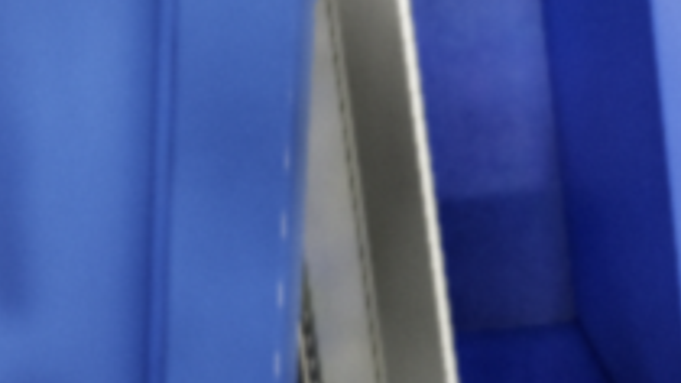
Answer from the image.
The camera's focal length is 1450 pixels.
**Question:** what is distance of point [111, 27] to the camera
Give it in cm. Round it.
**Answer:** 16cm.

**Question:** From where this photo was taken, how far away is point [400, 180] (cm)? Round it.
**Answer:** 23cm.

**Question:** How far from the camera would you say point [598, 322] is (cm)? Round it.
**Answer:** 67cm.

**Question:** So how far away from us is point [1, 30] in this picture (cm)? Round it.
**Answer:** 17cm.

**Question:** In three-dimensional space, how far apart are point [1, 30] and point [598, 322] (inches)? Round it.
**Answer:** 21in.

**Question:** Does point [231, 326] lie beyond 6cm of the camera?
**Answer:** Yes.

